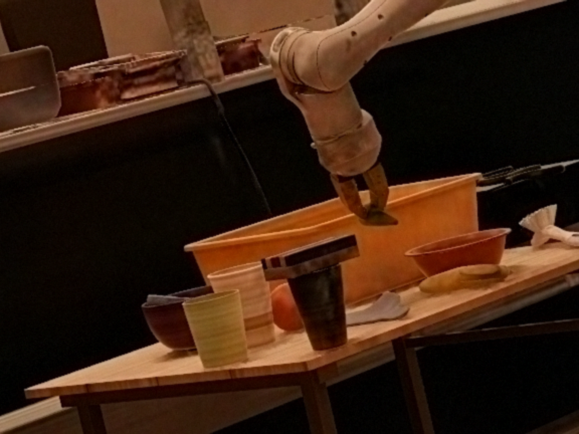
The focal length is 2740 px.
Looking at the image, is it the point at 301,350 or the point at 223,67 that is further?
the point at 223,67

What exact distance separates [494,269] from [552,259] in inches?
6.63

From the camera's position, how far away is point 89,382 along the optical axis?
3913mm

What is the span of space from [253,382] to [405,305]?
1.030 feet

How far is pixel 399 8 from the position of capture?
3.887m

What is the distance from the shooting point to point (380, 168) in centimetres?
394.8

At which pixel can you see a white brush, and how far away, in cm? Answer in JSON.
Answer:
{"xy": [534, 224], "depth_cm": 424.5}

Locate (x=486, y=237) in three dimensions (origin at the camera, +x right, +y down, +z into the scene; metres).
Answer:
(0.295, 0.031, 4.111)

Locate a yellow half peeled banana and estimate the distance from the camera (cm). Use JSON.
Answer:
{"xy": [473, 279], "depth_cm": 394.9}

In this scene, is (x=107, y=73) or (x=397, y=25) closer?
(x=397, y=25)

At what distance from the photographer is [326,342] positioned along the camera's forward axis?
3642 millimetres

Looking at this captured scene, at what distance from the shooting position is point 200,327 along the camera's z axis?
3.727 m

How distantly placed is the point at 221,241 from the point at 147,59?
1.490ft

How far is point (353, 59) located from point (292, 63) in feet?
0.285

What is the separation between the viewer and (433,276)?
13.036 ft

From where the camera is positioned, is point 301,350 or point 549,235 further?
point 549,235

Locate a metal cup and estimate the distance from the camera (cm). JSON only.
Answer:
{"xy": [325, 297], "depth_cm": 363.1}

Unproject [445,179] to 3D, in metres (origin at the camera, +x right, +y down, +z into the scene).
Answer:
(0.248, -0.060, 4.344)

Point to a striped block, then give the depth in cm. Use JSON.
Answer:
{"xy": [318, 259], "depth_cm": 363.8}

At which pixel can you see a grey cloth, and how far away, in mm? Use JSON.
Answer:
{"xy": [383, 307], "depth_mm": 3890}

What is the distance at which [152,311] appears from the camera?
12.981ft

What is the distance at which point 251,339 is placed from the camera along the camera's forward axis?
3.834m
